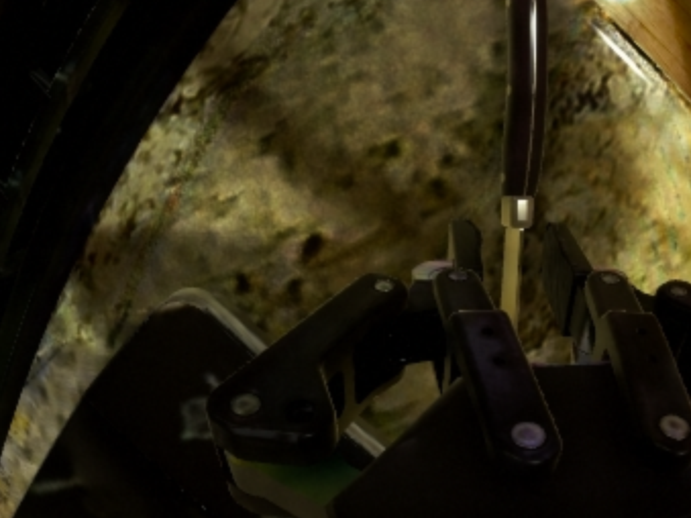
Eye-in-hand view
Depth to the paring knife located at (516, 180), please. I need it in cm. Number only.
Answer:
16.6
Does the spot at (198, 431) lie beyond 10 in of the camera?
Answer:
No
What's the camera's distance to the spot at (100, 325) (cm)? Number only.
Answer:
24.0
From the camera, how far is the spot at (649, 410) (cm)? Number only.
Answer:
6.8
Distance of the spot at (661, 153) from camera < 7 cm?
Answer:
No
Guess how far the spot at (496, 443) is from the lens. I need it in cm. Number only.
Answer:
6.8
